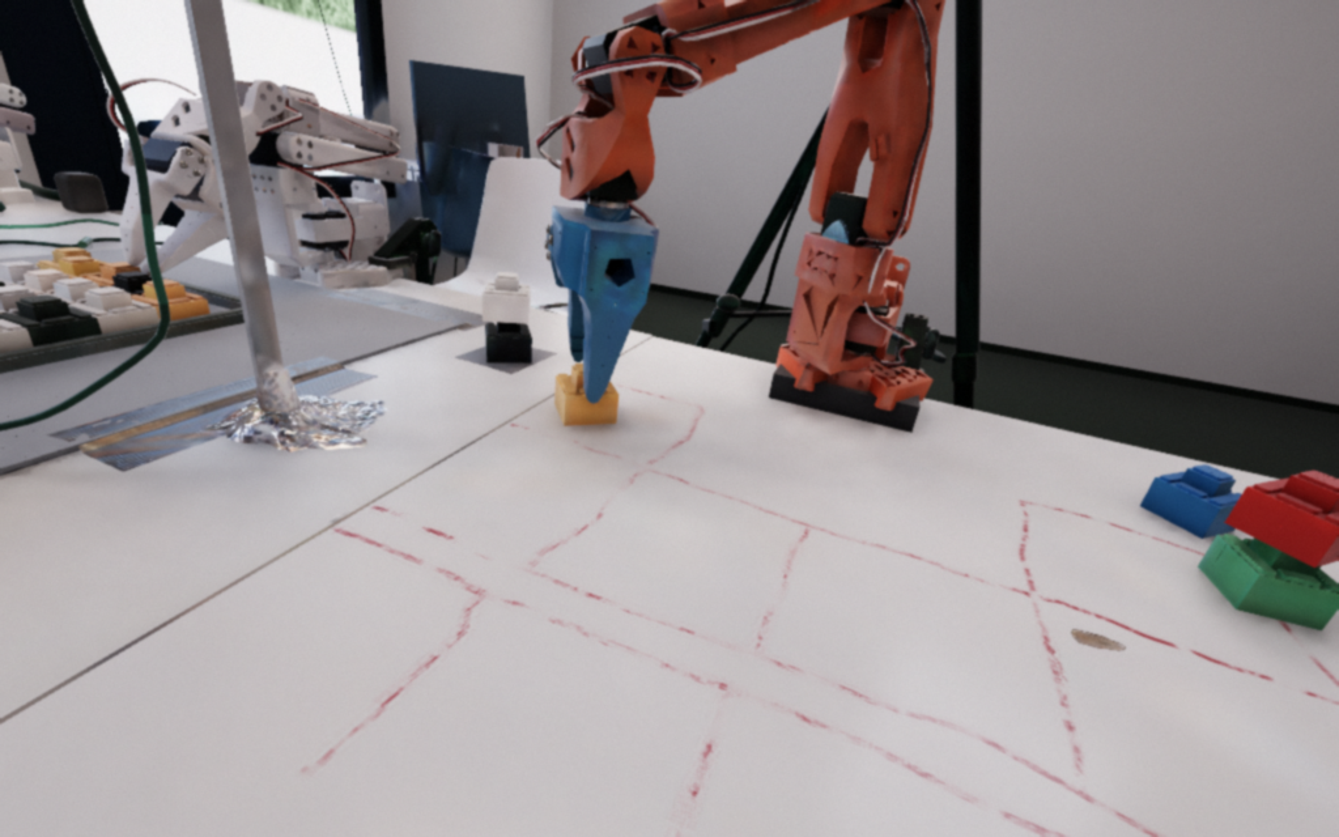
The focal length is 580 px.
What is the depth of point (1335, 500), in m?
0.234
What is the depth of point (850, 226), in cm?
34.5
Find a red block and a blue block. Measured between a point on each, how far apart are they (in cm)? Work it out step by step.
Red block: pixel (1271, 508), depth: about 24.6 cm
Blue block: pixel (1199, 506), depth: about 30.8 cm
Offset across the image: about 2.7 cm
Depth offset = 30.8 - 24.6 = 6.2 cm
Total distance = sqrt(offset across the image^2 + depth offset^2) = sqrt(2.7^2 + 6.2^2) = 6.8 cm
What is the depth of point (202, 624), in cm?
18.3
